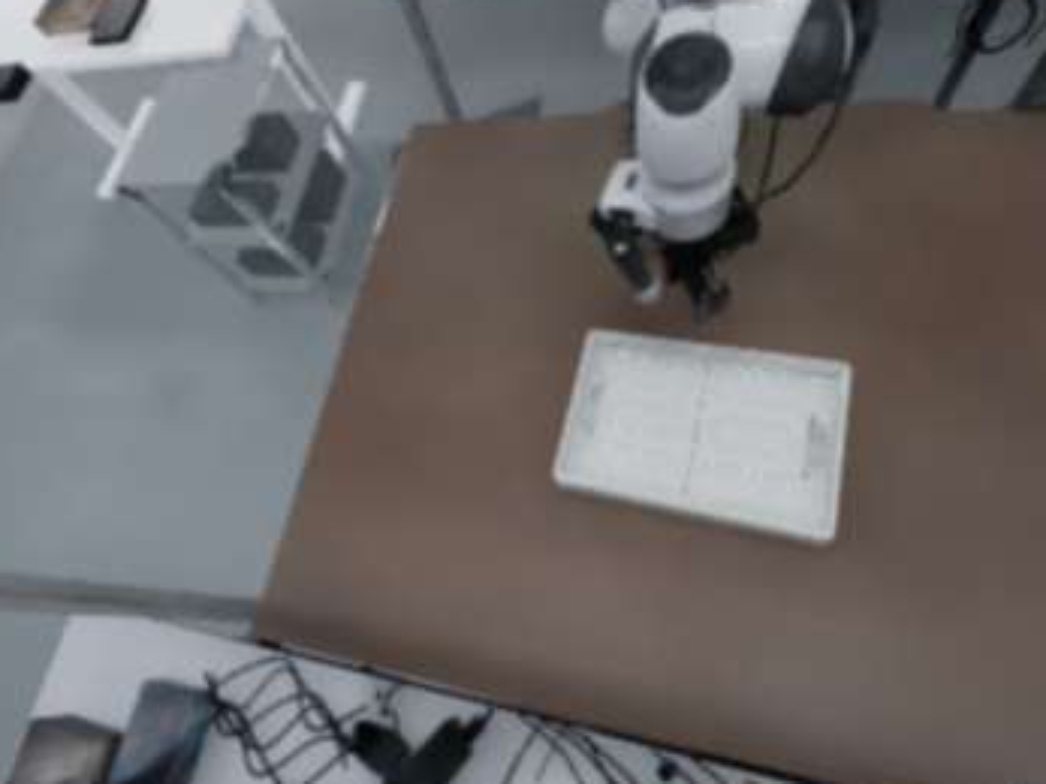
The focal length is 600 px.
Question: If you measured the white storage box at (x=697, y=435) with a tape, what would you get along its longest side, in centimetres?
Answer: 42.3

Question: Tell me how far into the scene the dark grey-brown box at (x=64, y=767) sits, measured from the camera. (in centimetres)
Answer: 98.5

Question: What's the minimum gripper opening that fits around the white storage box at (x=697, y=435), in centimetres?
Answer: 29.4

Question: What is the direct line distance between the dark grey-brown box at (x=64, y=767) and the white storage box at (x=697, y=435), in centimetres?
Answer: 117.6

